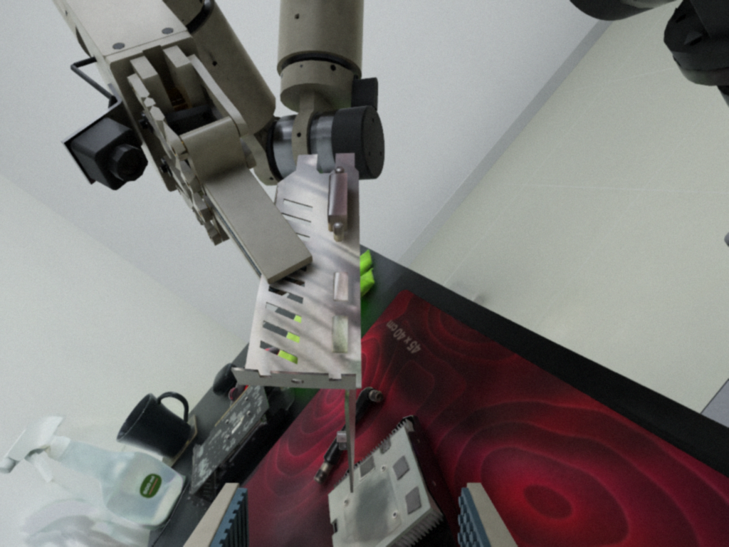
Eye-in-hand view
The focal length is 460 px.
Q: The spray bottle at x=133, y=491 or the square coaster at x=172, y=463: which one is nearer the camera? Reply in plain English.
A: It looks like the spray bottle is nearer.
Q: How much distance separates the camera from the spot at x=366, y=87? (Unit: millimeters) Reply in plain English.
A: Roughly 508mm.
Q: Could you estimate how far the black mug at x=144, y=429 is from the camera? (Unit: millimeters) Reply in plain English.
A: Its depth is about 813mm.
Q: Depth difference? the graphics card at x=238, y=438 vs. the spot at x=336, y=268. (Unit: millimeters) Reply in plain English.
A: Estimated 431mm.
Q: The spot at x=596, y=403 vs the spot at x=600, y=189: is the first one farther from the camera? Yes or no?
A: No.
Q: From this vantage point, how far off is the spot at x=609, y=194? (Unit: millimeters) Reply in plain English.
A: 1610mm.
Q: The spot at x=647, y=346: how much farther than the spot at x=178, y=521? (Unit: millimeters) Reply in plain English.
A: I'd say 467mm.
Q: The spray bottle at x=133, y=491 is how far from the square coaster at x=172, y=463? (Unit: millimeters) Reply in plain English.
A: Estimated: 163mm.
